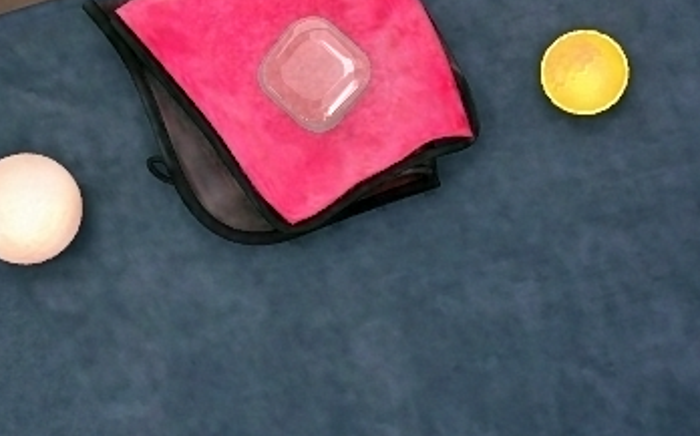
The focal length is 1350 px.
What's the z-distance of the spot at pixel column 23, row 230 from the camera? 73.3 cm
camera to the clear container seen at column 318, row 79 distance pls 71.7 cm
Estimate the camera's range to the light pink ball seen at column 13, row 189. 73.2 cm
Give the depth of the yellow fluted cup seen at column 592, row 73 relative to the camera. 75.2 cm
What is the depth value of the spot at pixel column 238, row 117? 75.6 cm
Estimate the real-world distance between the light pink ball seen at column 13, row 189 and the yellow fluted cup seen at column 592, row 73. 32.7 cm
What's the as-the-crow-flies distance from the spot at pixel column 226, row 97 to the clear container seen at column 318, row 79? 6.7 cm
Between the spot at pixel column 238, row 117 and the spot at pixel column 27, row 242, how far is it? 13.6 cm
